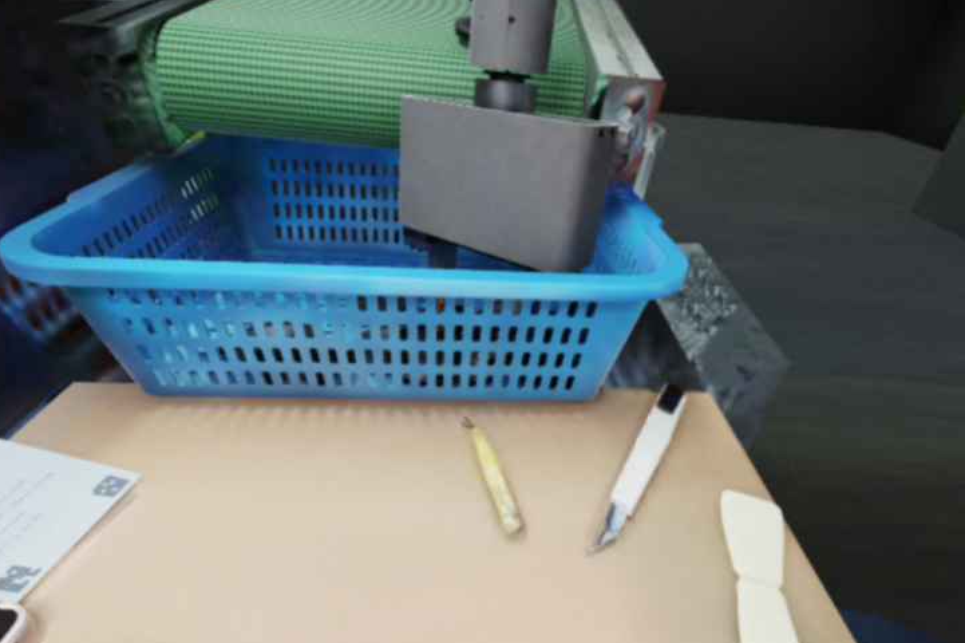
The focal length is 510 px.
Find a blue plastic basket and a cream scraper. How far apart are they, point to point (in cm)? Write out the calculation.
Blue plastic basket: at (253, 216), depth ≈ 53.6 cm
Cream scraper: at (758, 537), depth ≈ 28.2 cm
Difference across the image ≈ 46.7 cm
Depth difference = 53.6 - 28.2 = 25.4 cm
Distance = sqrt(difference across the image^2 + depth difference^2) = sqrt(46.7^2 + 25.4^2) = 53.2 cm
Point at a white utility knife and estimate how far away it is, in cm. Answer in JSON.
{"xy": [647, 444], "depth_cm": 33.2}
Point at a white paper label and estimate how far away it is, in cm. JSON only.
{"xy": [26, 532], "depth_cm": 25.4}
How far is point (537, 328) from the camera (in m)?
0.317
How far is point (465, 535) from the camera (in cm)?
27.5
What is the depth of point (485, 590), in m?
0.250
